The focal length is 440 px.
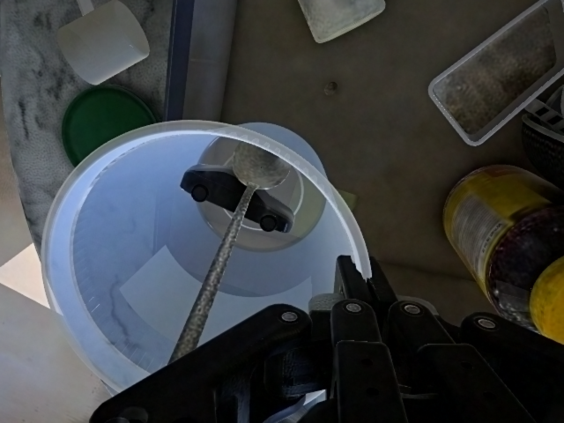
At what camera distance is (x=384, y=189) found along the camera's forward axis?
36.1 cm

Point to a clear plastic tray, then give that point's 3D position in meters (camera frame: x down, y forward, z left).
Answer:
(471, 106), at (-0.079, 0.333, -0.142)

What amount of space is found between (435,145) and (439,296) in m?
0.117

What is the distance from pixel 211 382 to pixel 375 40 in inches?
11.82

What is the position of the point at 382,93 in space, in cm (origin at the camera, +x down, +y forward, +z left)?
(-9.0, 34.0, -7.6)

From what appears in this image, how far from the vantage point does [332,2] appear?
0.917ft

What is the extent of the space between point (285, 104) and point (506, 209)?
6.99 inches

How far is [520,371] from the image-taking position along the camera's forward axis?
0.117 m

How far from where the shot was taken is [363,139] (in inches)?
13.84

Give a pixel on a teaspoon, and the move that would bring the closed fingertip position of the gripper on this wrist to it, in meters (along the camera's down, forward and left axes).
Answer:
(272,169), offset (-0.050, 0.093, 0.032)

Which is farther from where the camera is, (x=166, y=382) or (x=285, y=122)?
(x=285, y=122)

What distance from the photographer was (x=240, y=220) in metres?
0.222

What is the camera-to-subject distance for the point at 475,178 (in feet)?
1.074

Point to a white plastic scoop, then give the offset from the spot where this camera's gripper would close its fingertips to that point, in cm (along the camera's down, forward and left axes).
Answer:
(122, 36), offset (-14.8, 14.2, 13.9)

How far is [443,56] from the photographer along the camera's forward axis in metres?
0.327

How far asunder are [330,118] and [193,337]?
22.0 cm

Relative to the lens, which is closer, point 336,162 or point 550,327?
point 550,327

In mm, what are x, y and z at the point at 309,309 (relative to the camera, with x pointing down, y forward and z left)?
(29, 133, -8)

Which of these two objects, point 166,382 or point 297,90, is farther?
point 297,90

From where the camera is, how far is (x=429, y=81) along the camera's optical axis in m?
0.333
